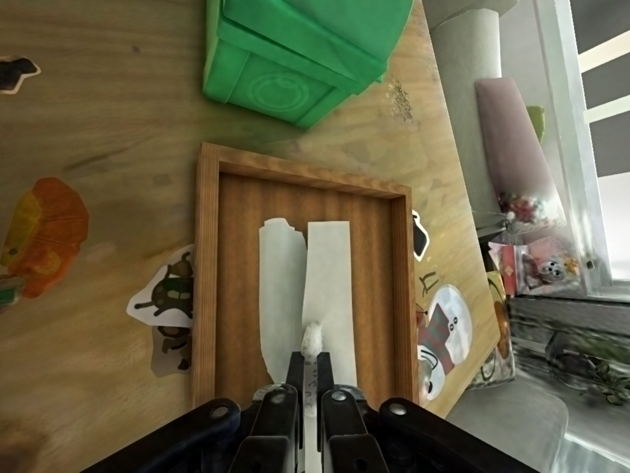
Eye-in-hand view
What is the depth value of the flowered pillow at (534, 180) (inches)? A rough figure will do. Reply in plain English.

About 40 in from the camera.

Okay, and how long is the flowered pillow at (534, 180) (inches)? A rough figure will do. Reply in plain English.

Roughly 27 in.

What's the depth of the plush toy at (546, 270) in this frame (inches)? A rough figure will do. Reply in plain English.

47 in from the camera.

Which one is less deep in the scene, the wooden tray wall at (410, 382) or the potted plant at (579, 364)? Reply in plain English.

The wooden tray wall is closest.

